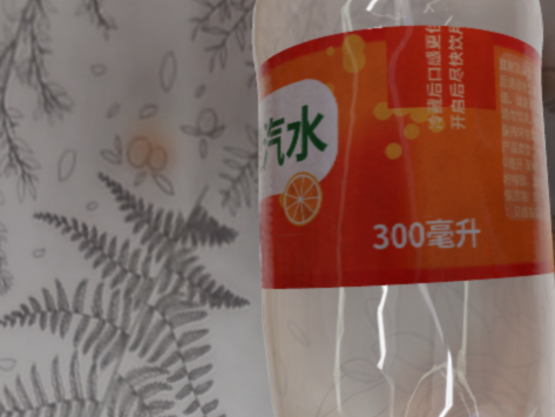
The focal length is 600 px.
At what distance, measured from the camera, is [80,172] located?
0.652 feet

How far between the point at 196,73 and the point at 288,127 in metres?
0.081

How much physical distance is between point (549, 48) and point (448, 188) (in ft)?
0.213

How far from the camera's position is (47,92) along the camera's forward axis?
0.204m

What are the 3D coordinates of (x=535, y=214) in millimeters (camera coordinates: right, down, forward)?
(46, 1, 101)

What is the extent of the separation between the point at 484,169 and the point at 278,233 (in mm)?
37

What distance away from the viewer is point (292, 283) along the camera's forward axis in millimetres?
103

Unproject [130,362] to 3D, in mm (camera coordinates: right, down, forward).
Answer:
(-43, 47, 191)

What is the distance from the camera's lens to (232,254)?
175 mm

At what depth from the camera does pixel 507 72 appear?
0.099 m

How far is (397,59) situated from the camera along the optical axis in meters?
0.097

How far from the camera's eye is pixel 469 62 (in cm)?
9.7

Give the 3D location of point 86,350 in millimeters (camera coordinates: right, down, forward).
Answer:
(-58, 45, 199)

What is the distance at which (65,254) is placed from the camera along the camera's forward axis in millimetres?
202

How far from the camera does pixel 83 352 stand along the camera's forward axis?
19.9cm
